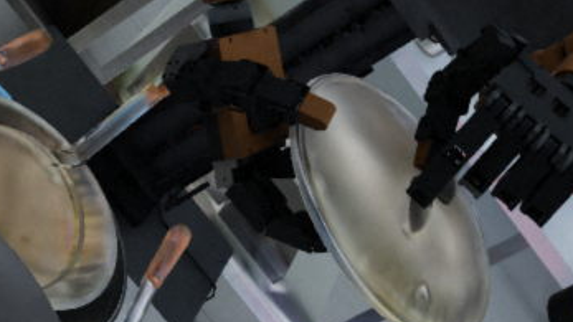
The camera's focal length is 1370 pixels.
Please tell me the depth of the steel ladle at (172, 243) as seen from the camera. I need it in m. Answer in JSON.
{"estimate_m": 1.70}

Please tell me the depth of the steel colander at (98, 248) as seen from the camera. I need it in m. Answer in JSON.
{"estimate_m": 1.39}

Please tell me the depth of the surface at (383, 10) as seen from the camera. I need it in m. Answer in JSON.
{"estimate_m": 2.08}

Please tell me the depth of the surface at (529, 205) as seen from the camera. I need it in m. Answer in JSON.
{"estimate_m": 1.24}

Please tell me the depth of the long-handled utensil at (0, 60) as seen from the camera. I need it in m. Answer in JSON.
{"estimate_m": 1.58}

